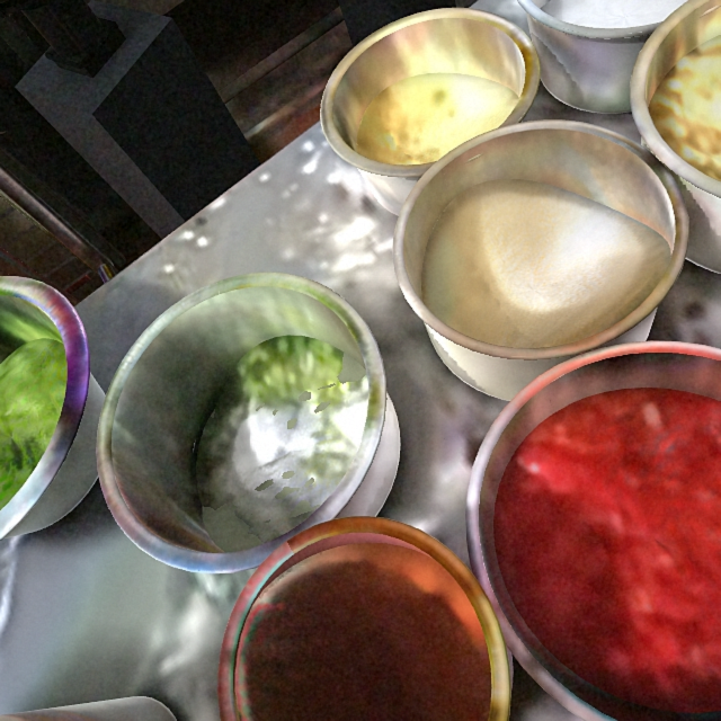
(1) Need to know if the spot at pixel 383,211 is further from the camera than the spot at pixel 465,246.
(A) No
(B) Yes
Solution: B
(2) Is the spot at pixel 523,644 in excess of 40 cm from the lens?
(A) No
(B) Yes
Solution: A
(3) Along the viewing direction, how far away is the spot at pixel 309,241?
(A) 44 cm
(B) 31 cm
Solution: A
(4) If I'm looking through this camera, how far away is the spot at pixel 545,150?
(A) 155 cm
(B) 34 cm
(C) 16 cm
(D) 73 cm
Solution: B
